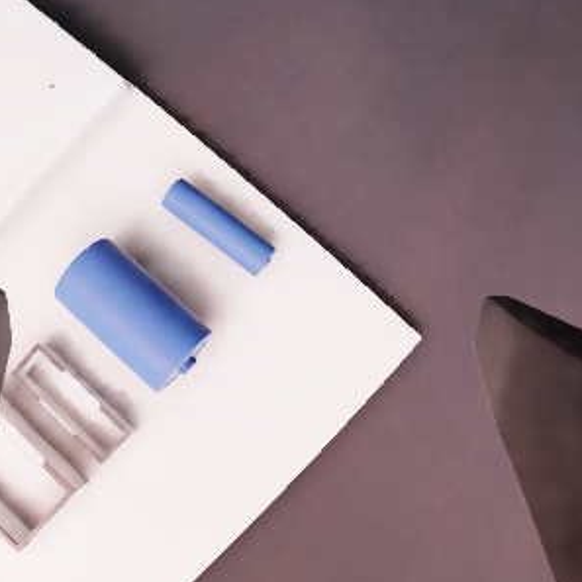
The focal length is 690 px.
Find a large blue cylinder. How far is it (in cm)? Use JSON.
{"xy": [140, 339], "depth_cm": 25.9}
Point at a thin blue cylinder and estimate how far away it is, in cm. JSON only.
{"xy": [198, 208], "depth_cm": 27.8}
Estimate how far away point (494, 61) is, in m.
0.291
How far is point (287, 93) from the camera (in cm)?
30.0
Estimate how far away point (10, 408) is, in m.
0.292
